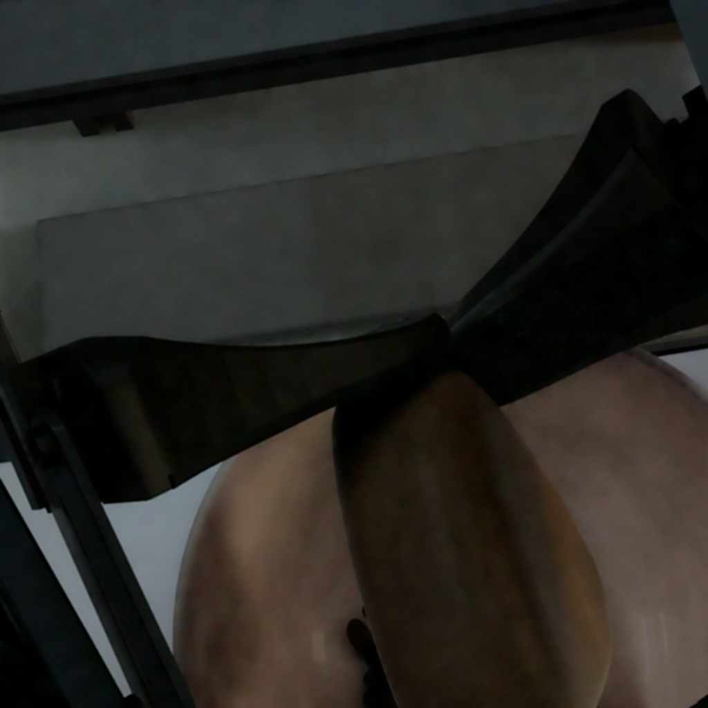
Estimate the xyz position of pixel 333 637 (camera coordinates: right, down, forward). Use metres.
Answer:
(-0.006, 0.077, 0.343)

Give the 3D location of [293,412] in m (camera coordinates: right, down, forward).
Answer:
(-0.010, 0.009, 0.200)

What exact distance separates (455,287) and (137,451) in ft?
1.60

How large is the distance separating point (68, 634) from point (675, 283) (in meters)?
0.15

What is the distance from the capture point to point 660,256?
0.827 feet

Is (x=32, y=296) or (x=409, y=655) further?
(x=32, y=296)

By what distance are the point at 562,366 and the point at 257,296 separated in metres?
0.40

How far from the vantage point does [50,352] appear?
0.607 ft

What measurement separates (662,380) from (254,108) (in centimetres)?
45.4

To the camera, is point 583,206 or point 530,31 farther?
point 530,31

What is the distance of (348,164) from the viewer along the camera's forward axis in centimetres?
69.3

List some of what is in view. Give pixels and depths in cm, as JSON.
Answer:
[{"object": "coffee bean", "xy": [358, 641], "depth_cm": 33.9}]

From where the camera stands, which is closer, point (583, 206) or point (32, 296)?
point (583, 206)

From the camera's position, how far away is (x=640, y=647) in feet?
1.11

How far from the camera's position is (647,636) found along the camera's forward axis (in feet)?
1.10

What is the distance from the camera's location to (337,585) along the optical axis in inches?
13.61

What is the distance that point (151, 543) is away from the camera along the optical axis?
0.37 metres

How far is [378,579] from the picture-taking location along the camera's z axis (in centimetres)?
20.9
